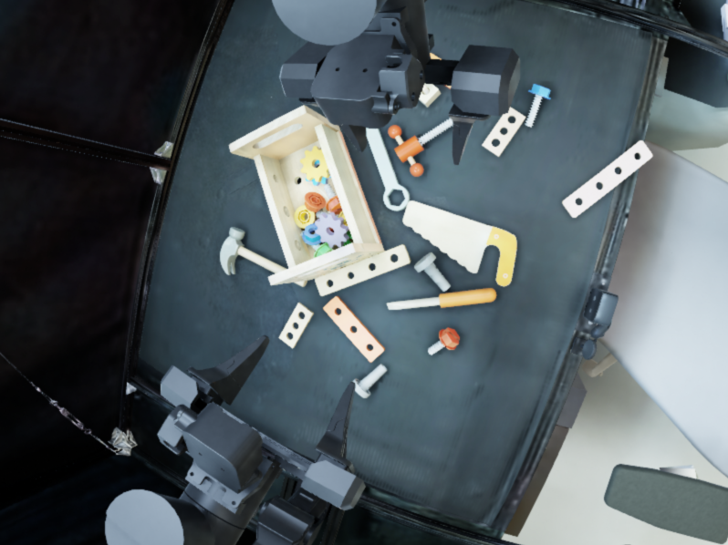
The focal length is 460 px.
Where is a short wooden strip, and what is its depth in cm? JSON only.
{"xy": [512, 127], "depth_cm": 64.2}
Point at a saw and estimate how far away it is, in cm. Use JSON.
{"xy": [430, 223], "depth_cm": 66.1}
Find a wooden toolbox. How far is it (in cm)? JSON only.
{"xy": [289, 146], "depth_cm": 67.0}
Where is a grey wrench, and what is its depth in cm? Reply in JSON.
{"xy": [390, 177], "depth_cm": 67.2}
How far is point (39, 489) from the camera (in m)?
0.531
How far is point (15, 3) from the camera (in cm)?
38.1
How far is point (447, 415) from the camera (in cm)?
64.8
